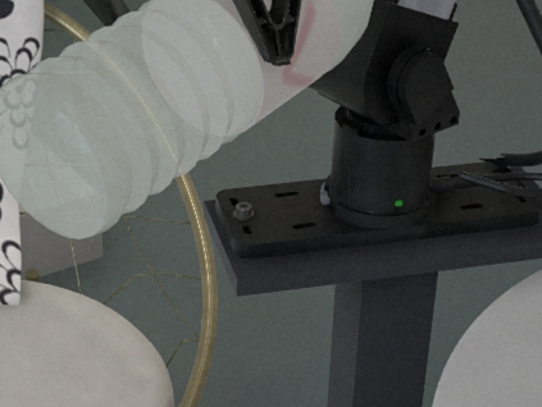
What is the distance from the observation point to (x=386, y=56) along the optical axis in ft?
2.147

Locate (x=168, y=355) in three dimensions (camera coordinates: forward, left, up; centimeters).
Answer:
(176.9, 15.4, -22.9)

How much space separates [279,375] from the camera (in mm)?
1736

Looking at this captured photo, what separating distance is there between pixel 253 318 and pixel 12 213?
86.6cm

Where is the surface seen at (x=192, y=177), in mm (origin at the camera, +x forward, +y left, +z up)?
(2254, 149, 50)

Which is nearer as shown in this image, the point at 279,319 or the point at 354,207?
the point at 354,207

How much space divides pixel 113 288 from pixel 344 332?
1169 millimetres

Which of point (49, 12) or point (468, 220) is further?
point (49, 12)

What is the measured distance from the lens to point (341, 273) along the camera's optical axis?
27.73 inches

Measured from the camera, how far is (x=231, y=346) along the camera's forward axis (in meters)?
1.794

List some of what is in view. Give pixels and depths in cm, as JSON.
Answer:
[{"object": "water bottle", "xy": [194, 85], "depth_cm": 44.0}]

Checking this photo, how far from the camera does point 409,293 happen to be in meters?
0.754

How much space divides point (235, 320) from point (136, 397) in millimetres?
944

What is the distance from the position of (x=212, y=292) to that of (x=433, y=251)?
0.904ft

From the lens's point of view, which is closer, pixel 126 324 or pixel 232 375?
pixel 126 324

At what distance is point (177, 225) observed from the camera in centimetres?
209.7

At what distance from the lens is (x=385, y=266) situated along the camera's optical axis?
27.97 inches

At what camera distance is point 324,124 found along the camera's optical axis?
97.20 inches
